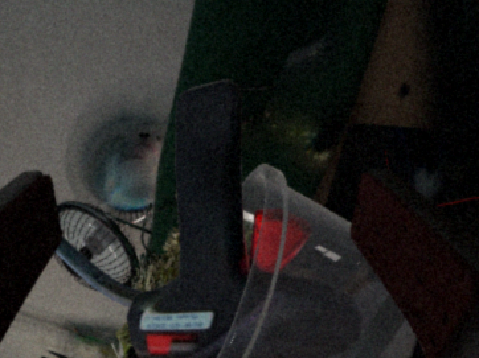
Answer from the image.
the spot at pixel (192, 44) up/down from approach axis (gripper frame) (inches; use signs: + is down): -1.5
the spot at pixel (192, 44) depth (inches): 10.3
lateral correction for the spot at pixel (299, 128) (inches; use signs: + is right): 3.2
the spot at pixel (364, 159) distance along gripper axis (inches): 6.0
lateral correction for the spot at pixel (364, 159) (inches; use signs: + is right): 4.6
